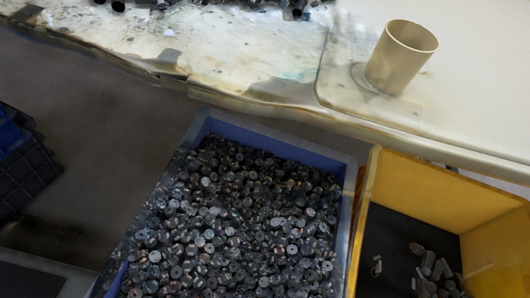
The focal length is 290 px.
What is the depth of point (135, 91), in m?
1.464
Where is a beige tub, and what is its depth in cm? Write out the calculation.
Pixel: (399, 69)
Opposite edges: (384, 92), (418, 24)
Apparent size = sqrt((418 - 384)**2 + (92 - 24)**2) = 76 px
Physical size ~ 13.8 cm
Distance from the camera = focal length * physical size / apparent size = 290 * 13.8 / 76 = 52.7 cm
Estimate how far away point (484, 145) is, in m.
0.535
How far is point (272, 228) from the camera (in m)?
0.564
